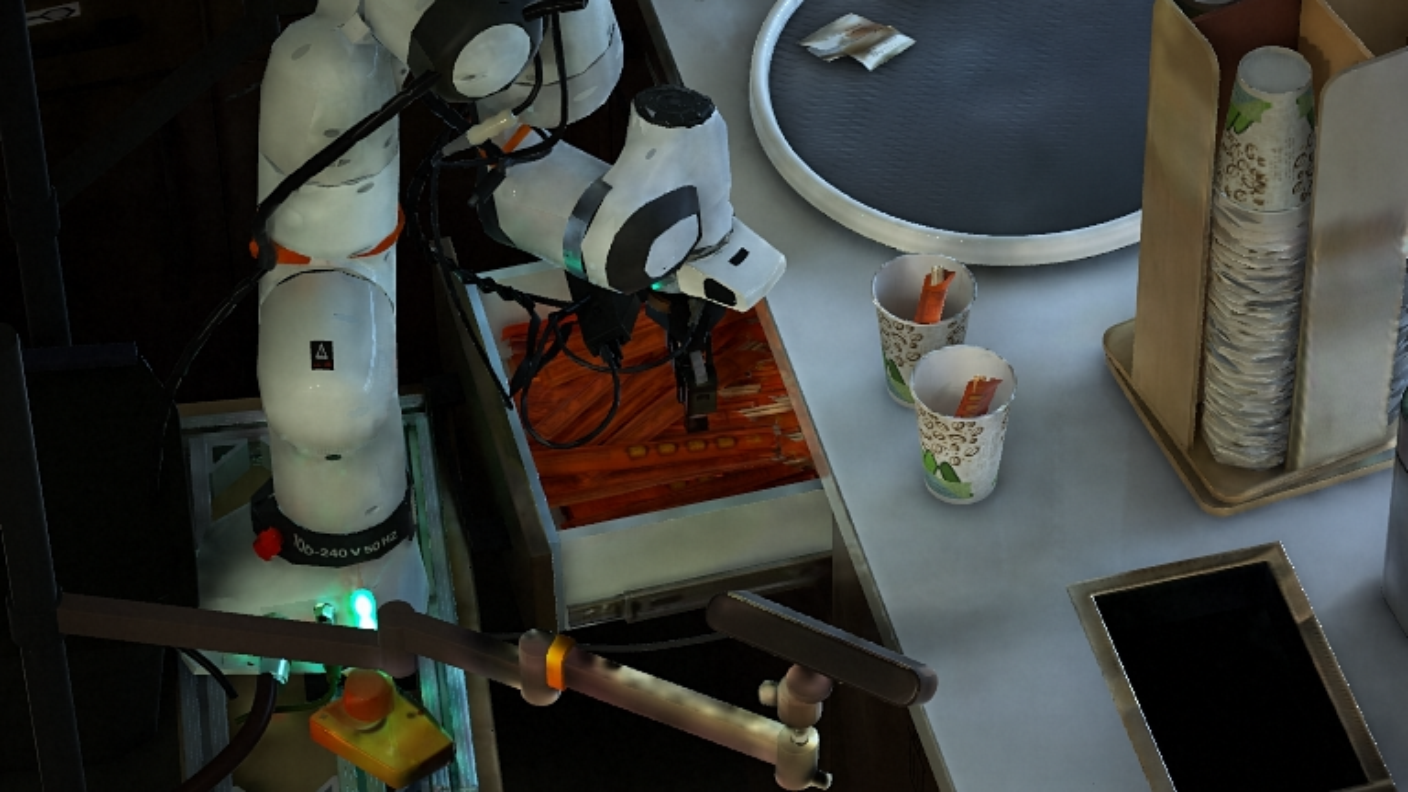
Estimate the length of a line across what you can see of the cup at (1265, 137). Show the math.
Physical size ≈ 13.5 cm
Edge pixels: (1259, 214), (1273, 45)
Apparent size = sqrt((1273 - 1259)^2 + (214 - 45)^2) = 170 px
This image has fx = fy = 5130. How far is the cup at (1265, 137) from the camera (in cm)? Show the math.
Depth = focal length * physical size / apparent size = 5130 * 13.5 / 170 = 407.4 cm
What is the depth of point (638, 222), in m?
4.21
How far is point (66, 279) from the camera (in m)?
5.16
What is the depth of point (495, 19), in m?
3.86
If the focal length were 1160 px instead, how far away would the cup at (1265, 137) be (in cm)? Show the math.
Depth = focal length * physical size / apparent size = 1160 * 13.5 / 170 = 92.1 cm
